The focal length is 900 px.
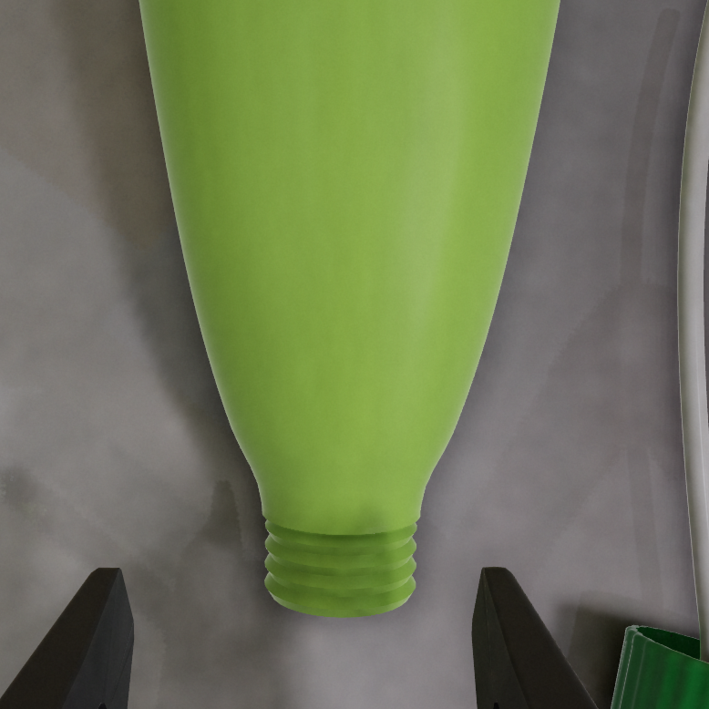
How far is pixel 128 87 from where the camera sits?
6.74 inches

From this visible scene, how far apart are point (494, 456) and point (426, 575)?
2.6cm

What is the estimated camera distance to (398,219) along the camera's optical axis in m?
0.12

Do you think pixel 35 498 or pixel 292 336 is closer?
pixel 292 336

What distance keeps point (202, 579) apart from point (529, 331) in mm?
77

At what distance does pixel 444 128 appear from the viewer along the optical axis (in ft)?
0.38

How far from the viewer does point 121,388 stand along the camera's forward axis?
6.62 inches

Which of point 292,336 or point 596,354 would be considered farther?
point 596,354

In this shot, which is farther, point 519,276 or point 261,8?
point 519,276

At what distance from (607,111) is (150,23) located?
0.09 m

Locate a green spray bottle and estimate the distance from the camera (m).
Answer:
[384, 83], 0.113 m

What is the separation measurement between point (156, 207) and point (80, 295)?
0.073 feet

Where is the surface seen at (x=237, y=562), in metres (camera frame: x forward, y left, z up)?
(0.167, 0.022, -0.039)

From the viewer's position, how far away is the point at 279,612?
0.17m

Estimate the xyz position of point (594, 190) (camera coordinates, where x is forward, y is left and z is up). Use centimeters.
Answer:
(17.3, -4.6, 3.2)

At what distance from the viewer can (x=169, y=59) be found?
0.12 m

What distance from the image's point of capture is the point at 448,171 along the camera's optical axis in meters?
0.12

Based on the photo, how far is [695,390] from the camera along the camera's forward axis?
153 mm
